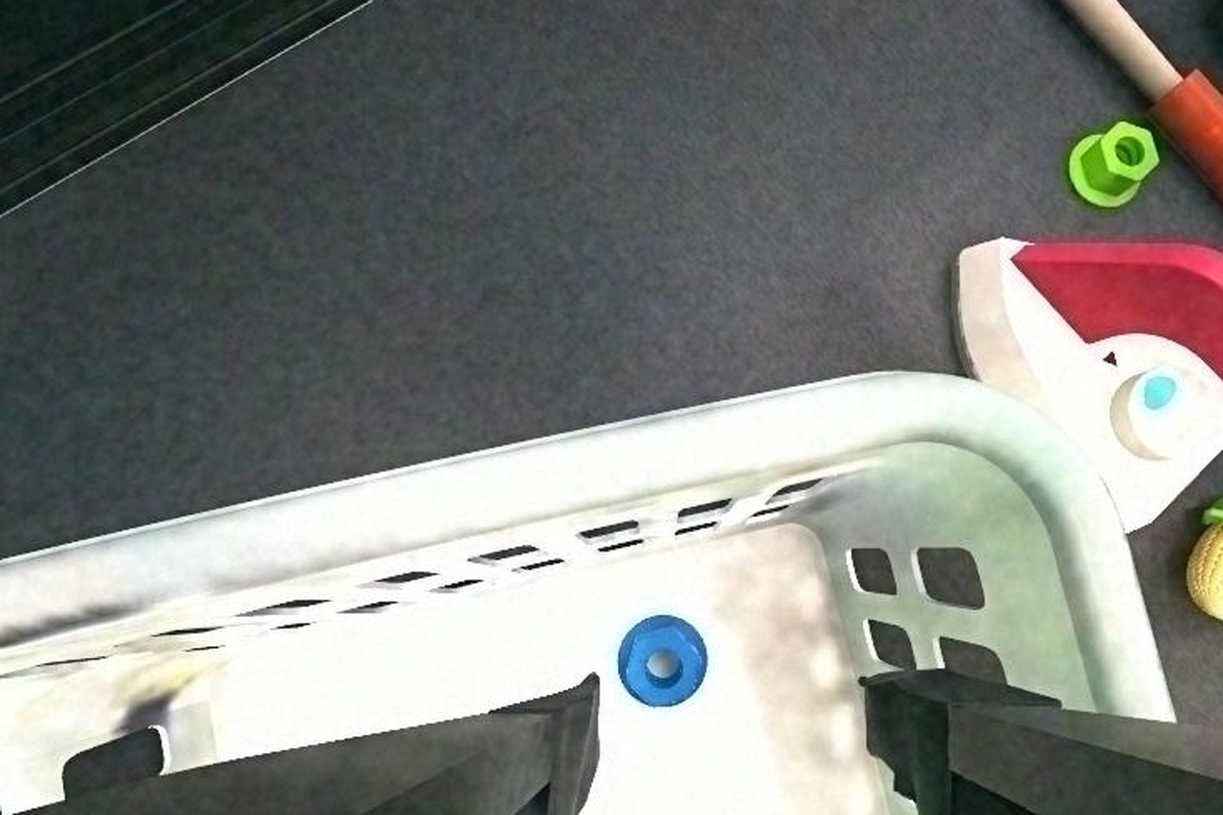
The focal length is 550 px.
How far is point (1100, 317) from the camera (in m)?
0.192
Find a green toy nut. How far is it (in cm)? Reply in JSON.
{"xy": [1112, 169], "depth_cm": 22.5}
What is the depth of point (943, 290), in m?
0.229
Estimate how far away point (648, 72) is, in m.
0.227
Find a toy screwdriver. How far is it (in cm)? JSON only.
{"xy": [1175, 107], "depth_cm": 23.0}
